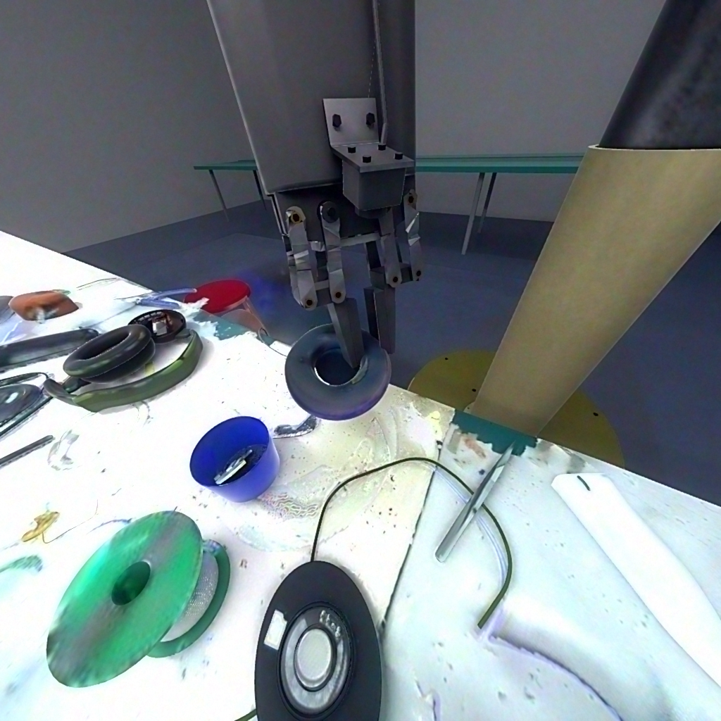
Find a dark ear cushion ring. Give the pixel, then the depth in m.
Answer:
(343, 391), 0.168 m

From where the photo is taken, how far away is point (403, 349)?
1.494m

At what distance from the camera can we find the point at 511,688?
0.144 meters

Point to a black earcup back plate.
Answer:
(331, 627)

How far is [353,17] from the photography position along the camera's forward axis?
10.7 cm

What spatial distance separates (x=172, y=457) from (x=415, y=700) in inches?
10.92

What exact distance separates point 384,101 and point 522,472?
295 millimetres

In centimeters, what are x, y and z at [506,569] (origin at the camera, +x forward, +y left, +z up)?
(18.2, -10.9, -15.6)

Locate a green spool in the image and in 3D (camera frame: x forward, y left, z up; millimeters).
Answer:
[133,611], at (132, 123, -136)

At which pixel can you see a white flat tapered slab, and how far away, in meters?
(646,563), 0.175 meters

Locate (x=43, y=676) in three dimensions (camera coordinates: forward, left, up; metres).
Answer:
(0.155, 0.201, -0.201)

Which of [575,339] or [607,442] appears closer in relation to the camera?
[575,339]

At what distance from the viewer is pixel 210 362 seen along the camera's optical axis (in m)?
0.369

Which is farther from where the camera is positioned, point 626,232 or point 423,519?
point 626,232

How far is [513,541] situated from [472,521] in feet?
0.101

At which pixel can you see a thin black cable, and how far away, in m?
[420,459], 0.241 m

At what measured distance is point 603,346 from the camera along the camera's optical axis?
380mm

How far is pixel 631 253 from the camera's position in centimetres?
29.2

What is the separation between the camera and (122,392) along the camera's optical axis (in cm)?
29.3

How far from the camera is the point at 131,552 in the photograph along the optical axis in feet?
0.497

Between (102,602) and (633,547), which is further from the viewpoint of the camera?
(633,547)

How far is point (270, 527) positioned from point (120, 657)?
98 mm
